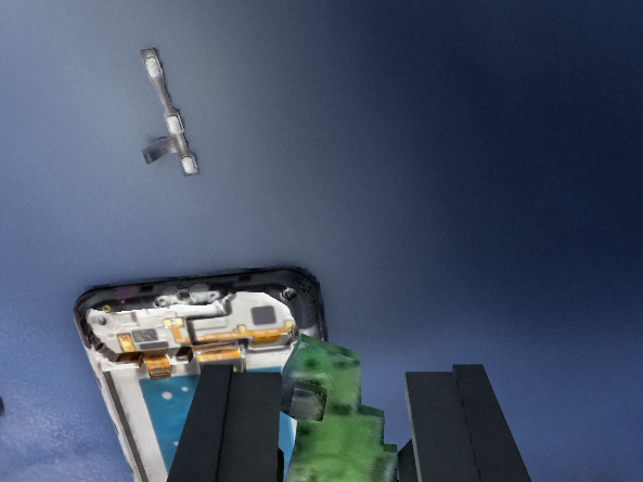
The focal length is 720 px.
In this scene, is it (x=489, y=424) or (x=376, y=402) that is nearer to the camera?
(x=489, y=424)

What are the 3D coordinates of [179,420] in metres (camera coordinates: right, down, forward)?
(-0.046, 0.059, 0.234)

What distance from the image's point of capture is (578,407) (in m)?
0.24

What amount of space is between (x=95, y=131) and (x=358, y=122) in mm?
68

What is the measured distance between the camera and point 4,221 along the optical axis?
0.20m

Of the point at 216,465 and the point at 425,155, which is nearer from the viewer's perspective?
the point at 216,465

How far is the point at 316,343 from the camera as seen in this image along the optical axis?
4.22 inches

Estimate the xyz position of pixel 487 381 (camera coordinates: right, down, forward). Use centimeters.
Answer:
(2.5, 2.1, 10.9)

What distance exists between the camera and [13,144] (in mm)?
186

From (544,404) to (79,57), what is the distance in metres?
0.18

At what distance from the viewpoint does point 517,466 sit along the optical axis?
0.10m

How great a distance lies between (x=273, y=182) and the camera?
0.19 meters

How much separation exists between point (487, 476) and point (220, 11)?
0.401 feet

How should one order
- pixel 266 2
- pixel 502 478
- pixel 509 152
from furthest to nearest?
pixel 509 152
pixel 266 2
pixel 502 478

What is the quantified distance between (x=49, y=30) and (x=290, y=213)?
7.6 centimetres

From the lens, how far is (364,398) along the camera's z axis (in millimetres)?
234

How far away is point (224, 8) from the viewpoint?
169 millimetres
